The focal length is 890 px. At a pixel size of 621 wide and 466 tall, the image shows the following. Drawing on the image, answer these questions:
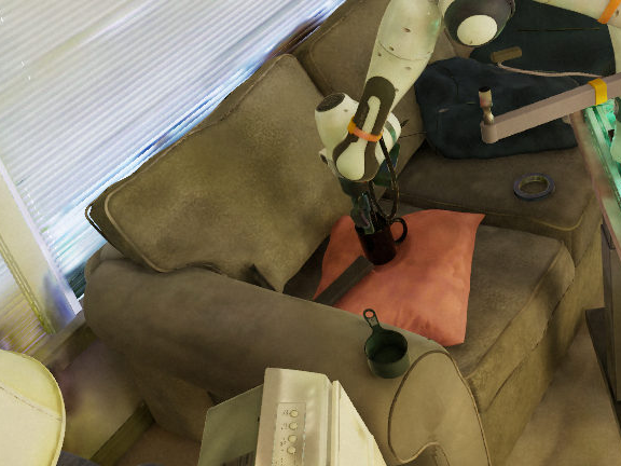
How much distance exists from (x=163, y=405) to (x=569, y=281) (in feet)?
3.702

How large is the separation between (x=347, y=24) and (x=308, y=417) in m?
1.393

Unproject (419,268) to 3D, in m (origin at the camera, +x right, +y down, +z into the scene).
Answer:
(0.259, 0.083, 2.083)

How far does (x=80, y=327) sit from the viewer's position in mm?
2294

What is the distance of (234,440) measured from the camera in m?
1.453

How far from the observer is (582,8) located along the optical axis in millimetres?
1537

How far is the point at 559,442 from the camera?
88.29 inches

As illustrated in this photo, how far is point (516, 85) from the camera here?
8.379ft

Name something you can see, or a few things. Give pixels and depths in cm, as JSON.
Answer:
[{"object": "dark rectangular bar", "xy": [347, 279], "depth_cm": 209.6}, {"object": "tape roll", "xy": [518, 184], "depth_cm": 238.0}]

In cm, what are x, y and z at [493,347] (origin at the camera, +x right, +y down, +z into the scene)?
(41.6, 26.1, 199.9)

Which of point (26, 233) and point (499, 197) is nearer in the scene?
point (26, 233)

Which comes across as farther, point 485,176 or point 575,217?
point 485,176

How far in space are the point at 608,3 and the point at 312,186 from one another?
980 millimetres

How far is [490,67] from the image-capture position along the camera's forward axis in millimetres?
2639

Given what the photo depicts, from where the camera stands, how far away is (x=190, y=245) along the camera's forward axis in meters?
2.072

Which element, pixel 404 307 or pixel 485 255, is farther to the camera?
pixel 485 255

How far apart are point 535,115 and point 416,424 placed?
74.0 centimetres

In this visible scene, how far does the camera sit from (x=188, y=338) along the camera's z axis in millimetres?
1912
